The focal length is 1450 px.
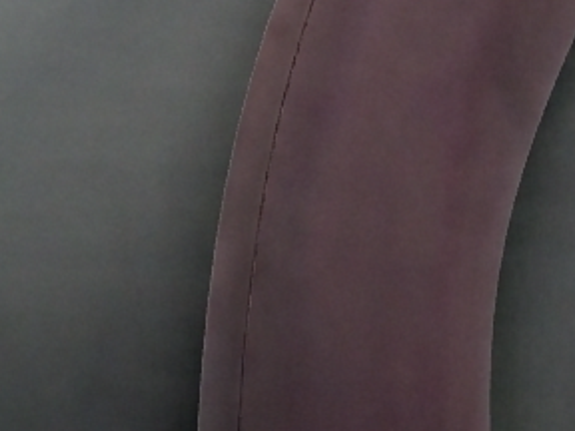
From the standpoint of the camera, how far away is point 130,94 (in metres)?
0.102

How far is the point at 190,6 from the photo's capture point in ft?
0.343

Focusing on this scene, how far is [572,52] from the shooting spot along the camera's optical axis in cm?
10.5

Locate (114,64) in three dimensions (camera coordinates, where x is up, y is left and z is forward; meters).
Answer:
(0.011, 0.012, 0.103)

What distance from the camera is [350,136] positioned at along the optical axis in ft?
0.230

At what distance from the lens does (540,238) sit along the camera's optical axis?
0.100m

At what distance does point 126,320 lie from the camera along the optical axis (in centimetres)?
9.7

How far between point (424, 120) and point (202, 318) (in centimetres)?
3.1

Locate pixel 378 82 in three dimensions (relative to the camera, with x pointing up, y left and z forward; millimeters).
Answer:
(6, -4, 71)

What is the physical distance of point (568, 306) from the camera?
99mm

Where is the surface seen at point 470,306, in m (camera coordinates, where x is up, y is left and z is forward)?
(-0.005, -0.009, 0.074)

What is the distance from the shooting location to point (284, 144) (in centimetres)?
7.0

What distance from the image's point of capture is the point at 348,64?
0.071m
